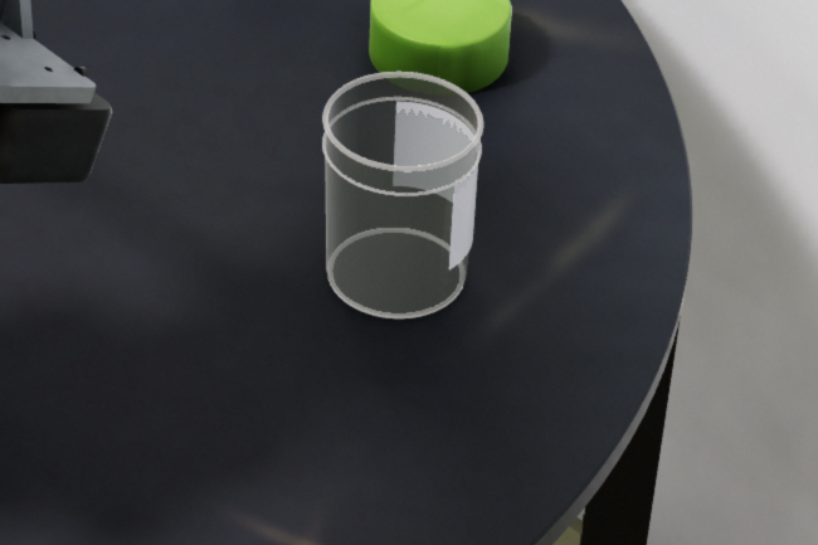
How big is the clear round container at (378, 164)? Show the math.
Physical size ~ 7.8 cm
Edge pixels: (402, 72), (402, 318)
Size in the image = 318 - 72 = 246 px
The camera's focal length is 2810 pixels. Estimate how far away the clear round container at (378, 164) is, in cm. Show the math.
Distance = focal length * physical size / size in the image = 2810 * 7.8 / 246 = 89.1 cm
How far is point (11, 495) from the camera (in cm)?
82.2
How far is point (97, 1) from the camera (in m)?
1.005
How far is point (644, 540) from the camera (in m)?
1.029
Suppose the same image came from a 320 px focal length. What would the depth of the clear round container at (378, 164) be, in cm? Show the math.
Distance = focal length * physical size / size in the image = 320 * 7.8 / 246 = 10.1 cm
